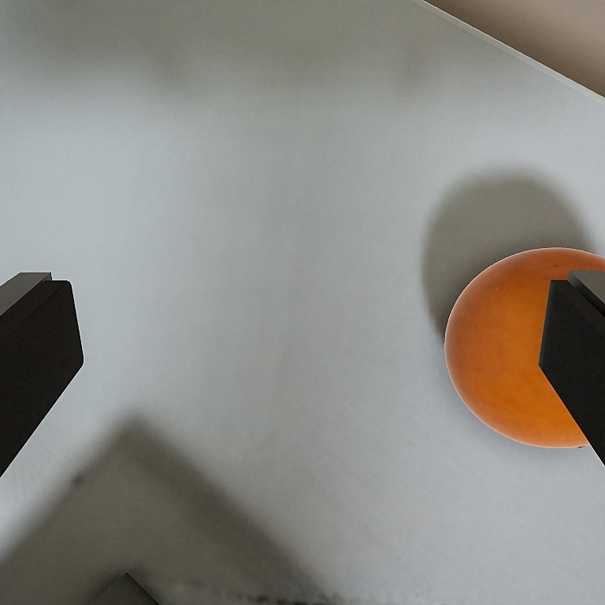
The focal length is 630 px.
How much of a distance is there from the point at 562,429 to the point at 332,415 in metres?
0.058

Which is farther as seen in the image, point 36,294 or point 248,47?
point 248,47

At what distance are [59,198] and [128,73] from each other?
0.135 feet

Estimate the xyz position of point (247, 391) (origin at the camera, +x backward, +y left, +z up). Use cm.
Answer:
(-16.6, 1.4, -2.3)

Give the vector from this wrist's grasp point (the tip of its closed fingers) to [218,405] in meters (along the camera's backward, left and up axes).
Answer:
(-0.083, 0.023, -0.024)

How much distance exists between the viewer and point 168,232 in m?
0.174

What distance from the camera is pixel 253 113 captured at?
17.9 centimetres

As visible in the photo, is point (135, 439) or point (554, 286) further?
point (135, 439)

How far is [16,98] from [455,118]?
4.93 inches

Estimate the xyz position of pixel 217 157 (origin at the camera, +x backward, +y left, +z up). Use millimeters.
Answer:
(-177, 24, 40)

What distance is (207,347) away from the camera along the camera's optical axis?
16.8 centimetres

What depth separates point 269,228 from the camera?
0.568 ft

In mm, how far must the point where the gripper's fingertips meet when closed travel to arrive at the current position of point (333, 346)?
85

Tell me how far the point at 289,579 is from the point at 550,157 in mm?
132

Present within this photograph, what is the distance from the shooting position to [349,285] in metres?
0.170

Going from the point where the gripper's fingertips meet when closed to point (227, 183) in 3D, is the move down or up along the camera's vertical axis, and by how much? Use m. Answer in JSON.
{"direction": "up", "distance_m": 0.036}

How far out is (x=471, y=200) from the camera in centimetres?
17.3

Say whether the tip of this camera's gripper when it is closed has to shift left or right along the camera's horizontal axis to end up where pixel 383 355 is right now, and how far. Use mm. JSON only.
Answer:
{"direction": "right", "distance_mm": 21}

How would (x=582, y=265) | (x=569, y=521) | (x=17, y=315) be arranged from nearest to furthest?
(x=17, y=315), (x=582, y=265), (x=569, y=521)

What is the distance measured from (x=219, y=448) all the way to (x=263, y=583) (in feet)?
0.115

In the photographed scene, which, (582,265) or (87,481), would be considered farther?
(87,481)

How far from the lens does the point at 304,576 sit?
15.8 cm

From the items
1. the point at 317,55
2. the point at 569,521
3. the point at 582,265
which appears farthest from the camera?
the point at 317,55

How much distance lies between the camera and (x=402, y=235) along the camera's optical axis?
0.564ft

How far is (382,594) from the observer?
0.516 feet

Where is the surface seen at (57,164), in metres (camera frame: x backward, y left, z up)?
(-0.178, 0.069, 0.039)

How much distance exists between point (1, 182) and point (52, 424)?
0.069 metres
